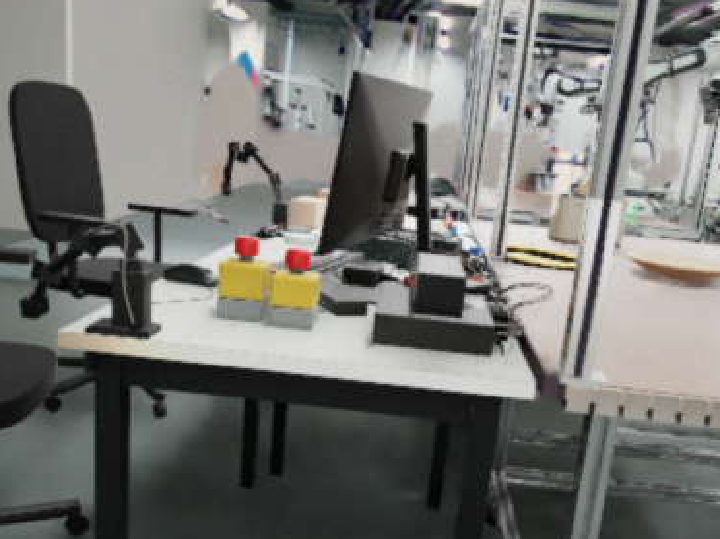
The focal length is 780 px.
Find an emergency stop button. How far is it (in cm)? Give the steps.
Position in the image: (239, 285)
Edges: (242, 321), (247, 236)
Span in pixels = √((247 − 242)² + (321 − 236)²) = 85 px
Physical span ≈ 13.6 cm
Distance = focal length × physical span ÷ span in pixels = 780 × 13.6 ÷ 85 = 124.8 cm
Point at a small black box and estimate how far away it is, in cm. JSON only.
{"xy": [443, 285], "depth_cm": 120.0}
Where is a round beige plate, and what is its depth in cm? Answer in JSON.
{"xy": [664, 270], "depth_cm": 215.1}
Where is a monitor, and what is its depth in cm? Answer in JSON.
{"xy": [379, 128], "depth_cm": 144.3}
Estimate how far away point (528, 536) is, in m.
2.23
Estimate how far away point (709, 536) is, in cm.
234.1
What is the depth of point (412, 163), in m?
1.54
